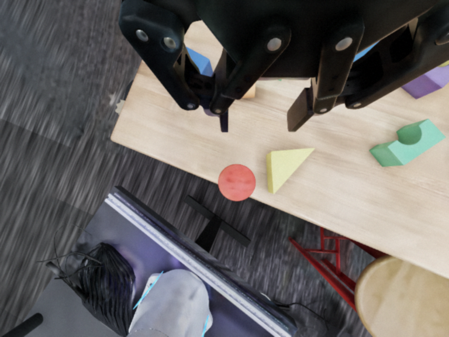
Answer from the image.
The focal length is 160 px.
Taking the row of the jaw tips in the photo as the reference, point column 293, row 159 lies below it.
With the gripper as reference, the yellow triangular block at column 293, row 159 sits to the right.
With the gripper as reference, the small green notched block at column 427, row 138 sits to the right.
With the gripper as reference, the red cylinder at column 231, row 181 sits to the left.
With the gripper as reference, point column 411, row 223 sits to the right.
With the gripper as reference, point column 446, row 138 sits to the right.
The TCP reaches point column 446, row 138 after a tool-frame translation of 35.4 cm to the right, 2.9 cm up and 11.7 cm forward.
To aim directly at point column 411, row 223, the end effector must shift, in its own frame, down.
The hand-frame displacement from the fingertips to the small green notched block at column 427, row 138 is 28.1 cm to the right, 1.8 cm up and 8.6 cm forward.
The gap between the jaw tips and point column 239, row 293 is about 40.7 cm.
